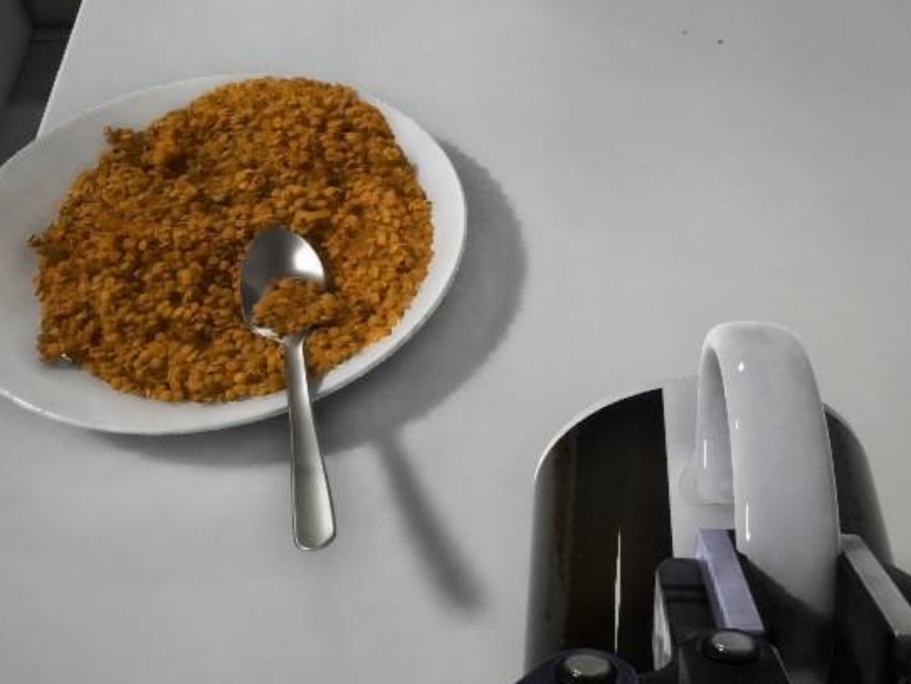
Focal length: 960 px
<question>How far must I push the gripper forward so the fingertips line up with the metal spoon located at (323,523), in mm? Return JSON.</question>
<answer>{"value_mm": 98}</answer>
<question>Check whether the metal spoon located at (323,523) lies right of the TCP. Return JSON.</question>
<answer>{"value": false}</answer>
